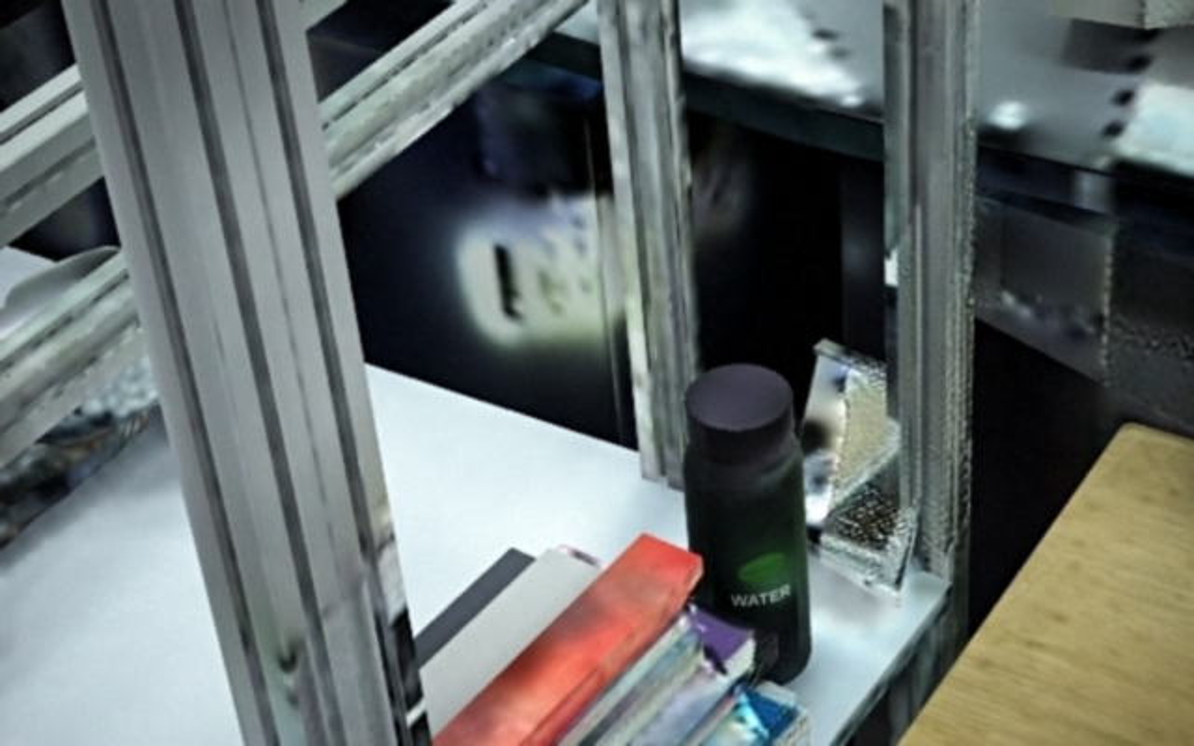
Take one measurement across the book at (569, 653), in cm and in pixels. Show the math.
True span: about 5.0 cm
Opposite edges: (545, 628), (603, 688)
Span in pixels = sqrt((603 - 545)^2 + (688 - 628)^2) = 83 px
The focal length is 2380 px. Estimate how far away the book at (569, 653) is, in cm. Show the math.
Distance = focal length * true span / span in pixels = 2380 * 5.0 / 83 = 143.4 cm
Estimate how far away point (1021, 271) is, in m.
2.230
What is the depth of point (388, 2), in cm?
248.4
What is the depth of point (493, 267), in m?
2.635
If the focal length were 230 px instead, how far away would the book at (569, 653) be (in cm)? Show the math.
Distance = focal length * true span / span in pixels = 230 * 5.0 / 83 = 13.9 cm
